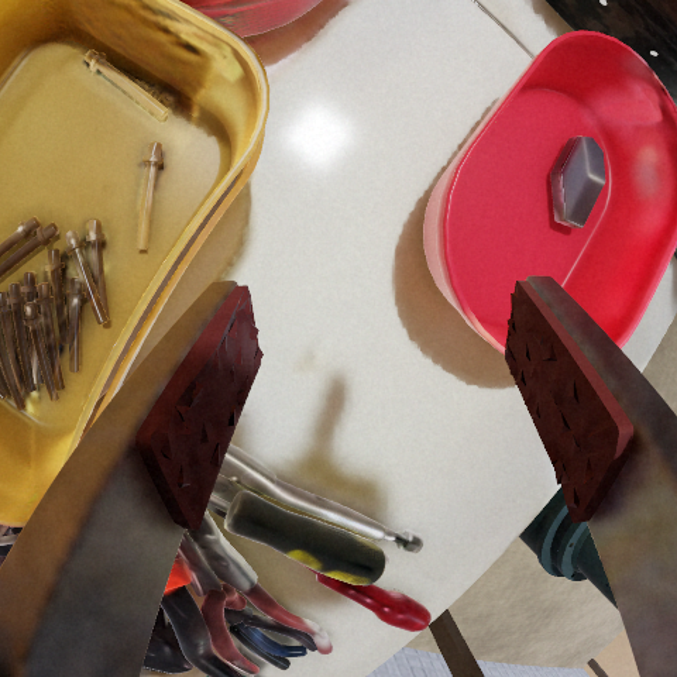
1. Before grasping the spot at (588, 177), does the gripper need to go left? Write 1 for yes and 0 for no.
0
2. Before grasping the spot at (208, 554), does the gripper need to go left? Write 1 for yes and 0 for no.
1
3. Before grasping the long bolt at (33, 246), does the gripper need to go left? Write 1 for yes and 0 for no.
1
4. Before grasping the spot at (83, 347), does the gripper need to go left? Write 1 for yes and 0 for no.
1
5. Teleop check — nudging the hand 0.04m forward, would it still be short of the long bolt at (33, 246)? Write 1 for yes and 0 for no.
1
6. remaining TCP advance to the spot at (208, 554) in meters? Roughly is fine.
0.05m.
7. Gripper-frame vertical error to the spot at (588, 177) in meters? Roughly is fine.
0.01m up.
8. In image space from the wrist cam, does the gripper go up or down toward the spot at (83, 347)?
Down.
